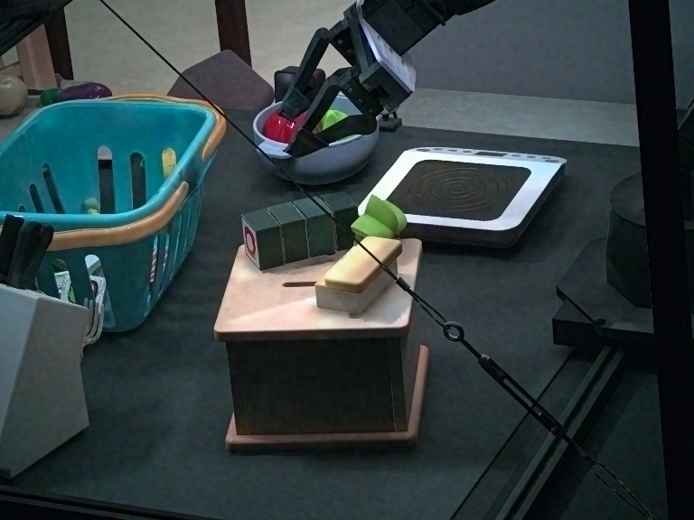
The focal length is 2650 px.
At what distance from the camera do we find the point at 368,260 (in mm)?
2040

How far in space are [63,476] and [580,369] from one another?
0.427 meters

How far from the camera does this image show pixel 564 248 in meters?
2.344

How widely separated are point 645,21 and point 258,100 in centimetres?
154.4

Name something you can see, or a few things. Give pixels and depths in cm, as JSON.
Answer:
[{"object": "kitchen knife", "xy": [28, 231], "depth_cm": 206.8}, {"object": "green sushi slice", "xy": [263, 227], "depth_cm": 209.6}, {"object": "wooden box", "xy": [361, 370], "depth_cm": 203.7}]

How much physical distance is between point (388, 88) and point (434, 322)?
0.827 feet

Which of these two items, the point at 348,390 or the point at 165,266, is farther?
the point at 165,266

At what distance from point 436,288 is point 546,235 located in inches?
5.27

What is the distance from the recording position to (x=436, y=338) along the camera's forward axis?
7.272ft

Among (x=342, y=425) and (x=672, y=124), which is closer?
(x=672, y=124)

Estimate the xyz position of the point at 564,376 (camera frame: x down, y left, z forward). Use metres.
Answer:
(0.095, -0.176, 2.142)

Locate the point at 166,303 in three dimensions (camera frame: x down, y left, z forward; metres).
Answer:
(0.038, 0.157, 2.314)

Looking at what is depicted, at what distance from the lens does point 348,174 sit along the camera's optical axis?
8.164 ft

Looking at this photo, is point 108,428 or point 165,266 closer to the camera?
point 108,428

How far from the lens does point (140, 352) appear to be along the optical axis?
2.238m

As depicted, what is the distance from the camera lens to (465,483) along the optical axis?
200.6 centimetres

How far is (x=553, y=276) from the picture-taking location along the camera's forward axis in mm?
2298

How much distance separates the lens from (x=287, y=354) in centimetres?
203.7
